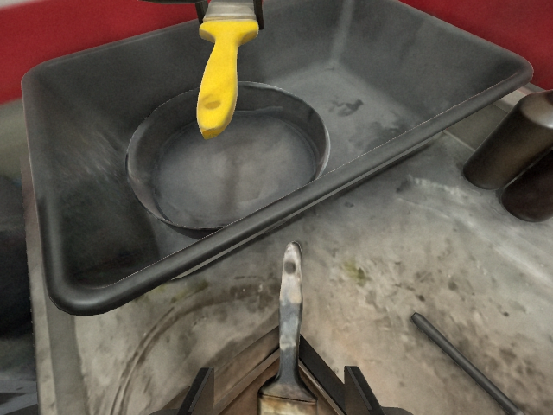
larger camera distance the brown bottle @ (x=536, y=118) or the dirty paint brush @ (x=294, y=398) ... The brown bottle.
the yellow paint brush @ (x=233, y=29) distance to camera ... 21 centimetres.
the yellow paint brush @ (x=233, y=29)–the brown bottle @ (x=536, y=118) distance ... 34 centimetres.
depth at the spot at (x=139, y=194) ... 33 centimetres.
Distance (the dirty paint brush @ (x=294, y=398), the spot at (x=139, y=194)) ... 29 centimetres.
